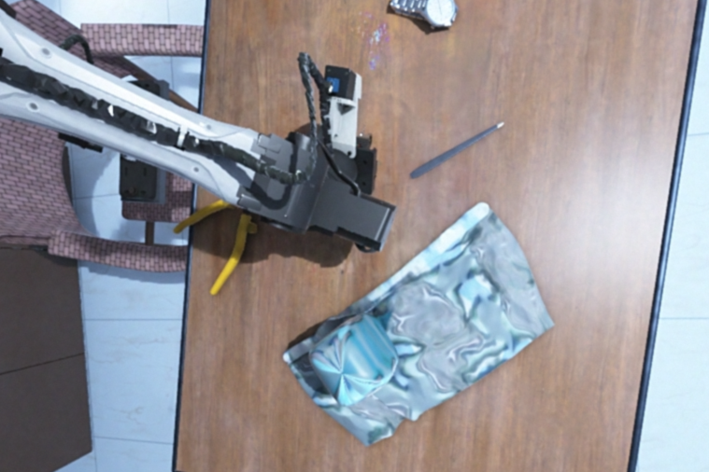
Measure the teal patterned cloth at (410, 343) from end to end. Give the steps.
Physical span: about 38.5 cm
Opposite edges: (324, 410), (525, 257)
Span in the image = sqrt((525 - 324)^2 + (410 - 257)^2) = 253 px
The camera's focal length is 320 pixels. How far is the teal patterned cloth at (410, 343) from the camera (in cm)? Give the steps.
Depth = focal length * physical span / span in the image = 320 * 38.5 / 253 = 48.7 cm
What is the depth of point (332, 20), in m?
0.51
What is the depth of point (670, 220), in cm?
42.4
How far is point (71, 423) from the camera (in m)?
1.52
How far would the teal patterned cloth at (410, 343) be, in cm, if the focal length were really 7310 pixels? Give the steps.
Depth = focal length * physical span / span in the image = 7310 * 38.5 / 253 = 1112.4 cm
